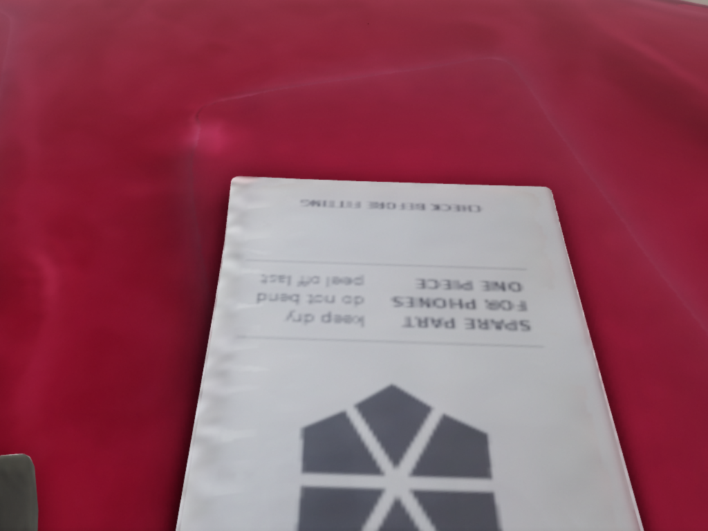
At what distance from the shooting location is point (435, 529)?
0.369ft

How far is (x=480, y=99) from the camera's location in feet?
0.644

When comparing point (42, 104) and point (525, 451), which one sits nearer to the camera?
point (525, 451)

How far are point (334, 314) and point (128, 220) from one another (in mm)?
64

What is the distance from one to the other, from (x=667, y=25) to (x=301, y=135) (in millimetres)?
134

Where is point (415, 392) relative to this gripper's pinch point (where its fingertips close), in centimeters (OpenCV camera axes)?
(0.7, -0.5, 4.3)

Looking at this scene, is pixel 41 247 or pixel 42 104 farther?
pixel 42 104

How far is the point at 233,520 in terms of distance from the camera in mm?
113

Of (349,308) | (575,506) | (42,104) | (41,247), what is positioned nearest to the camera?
(575,506)

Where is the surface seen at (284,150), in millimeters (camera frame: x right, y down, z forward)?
(-20, -33, 183)

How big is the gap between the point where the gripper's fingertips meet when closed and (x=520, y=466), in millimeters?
43

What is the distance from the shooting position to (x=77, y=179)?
176 millimetres

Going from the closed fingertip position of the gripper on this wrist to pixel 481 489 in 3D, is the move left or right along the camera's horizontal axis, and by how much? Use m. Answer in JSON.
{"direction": "right", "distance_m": 0.018}

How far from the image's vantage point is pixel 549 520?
11.3 centimetres

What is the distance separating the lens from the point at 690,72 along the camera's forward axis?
0.204m

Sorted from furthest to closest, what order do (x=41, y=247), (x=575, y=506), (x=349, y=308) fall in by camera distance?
(x=41, y=247) → (x=349, y=308) → (x=575, y=506)

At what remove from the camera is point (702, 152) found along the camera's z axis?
0.181 m

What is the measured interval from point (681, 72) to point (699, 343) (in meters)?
0.102

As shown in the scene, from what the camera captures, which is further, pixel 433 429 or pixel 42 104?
pixel 42 104

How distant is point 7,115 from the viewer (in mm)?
193

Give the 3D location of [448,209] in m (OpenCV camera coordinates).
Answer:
(0.023, -0.014, 0.159)

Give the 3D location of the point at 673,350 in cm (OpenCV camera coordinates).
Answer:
(7.0, 1.9, 14.2)

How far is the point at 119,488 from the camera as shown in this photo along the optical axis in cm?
12.4

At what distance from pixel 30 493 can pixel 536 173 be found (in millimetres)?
142

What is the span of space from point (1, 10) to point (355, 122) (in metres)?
0.139
